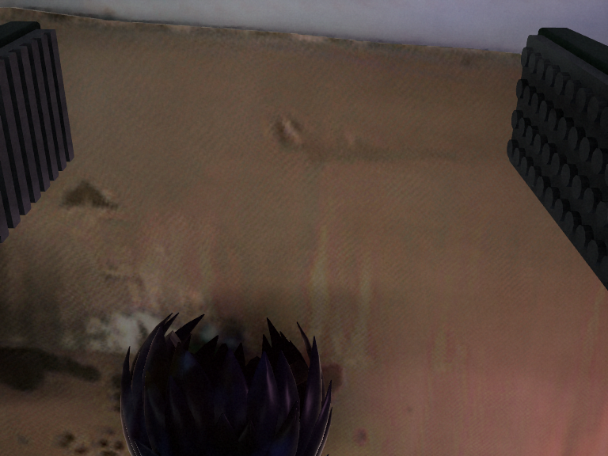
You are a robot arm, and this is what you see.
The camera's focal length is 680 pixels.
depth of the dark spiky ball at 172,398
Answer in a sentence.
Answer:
The dark spiky ball at 172,398 appears at a camera distance of 16.4 centimetres.
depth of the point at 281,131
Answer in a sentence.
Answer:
The point at 281,131 appears at a camera distance of 20.3 centimetres.
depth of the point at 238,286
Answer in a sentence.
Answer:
The point at 238,286 appears at a camera distance of 21.6 centimetres.
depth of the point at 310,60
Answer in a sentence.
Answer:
The point at 310,60 appears at a camera distance of 19.7 centimetres.
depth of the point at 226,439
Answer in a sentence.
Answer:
The point at 226,439 appears at a camera distance of 16.3 centimetres.
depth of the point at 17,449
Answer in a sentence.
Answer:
The point at 17,449 appears at a camera distance of 23.3 centimetres.
